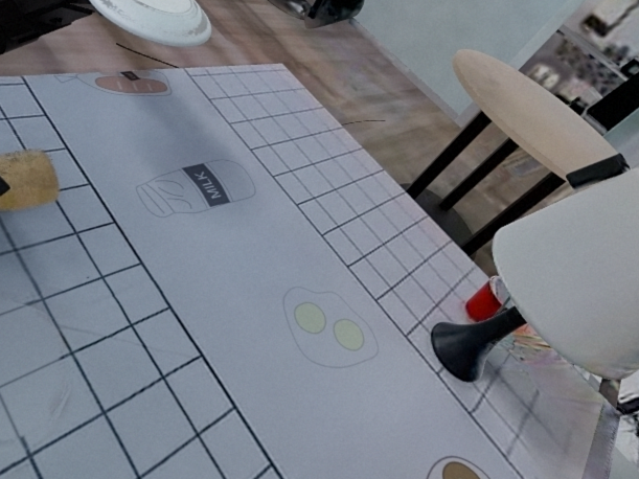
Relative to the camera, the white plate @ (141, 12) sits at a depth of 46 centimetres.
Point (591, 276) has a depth from the camera of 50 centimetres.
Relative to the camera, point (610, 182) sits at a depth of 53 centimetres.
distance from the white plate @ (141, 12) to point (610, 182) is roughly 57 centimetres
From the viewpoint of this photo, point (157, 9) is 47 centimetres away.
The real-world distance between point (613, 340) and point (527, 313) is approximately 8 centimetres.
Out of point (169, 20) and point (23, 15), closest to the camera is point (169, 20).
The z-distance from the camera to point (613, 340) is 51 centimetres.
